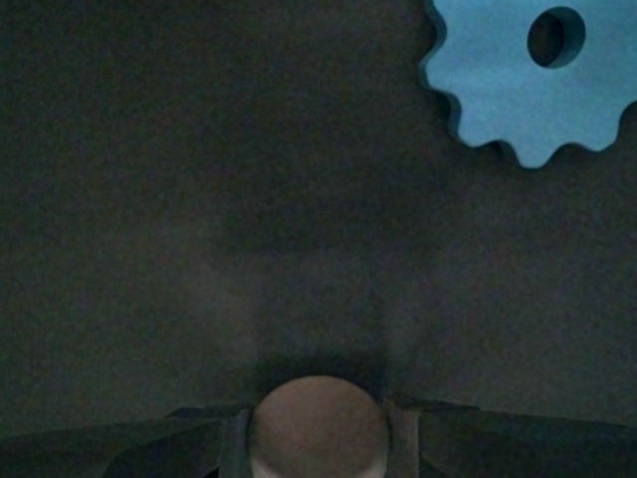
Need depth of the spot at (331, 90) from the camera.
10.9 cm.
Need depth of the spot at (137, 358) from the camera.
13.2 cm.
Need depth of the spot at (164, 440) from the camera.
6.9 cm.
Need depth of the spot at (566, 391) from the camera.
13.6 cm.
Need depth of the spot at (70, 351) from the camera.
13.2 cm.
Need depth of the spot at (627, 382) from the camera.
13.4 cm.
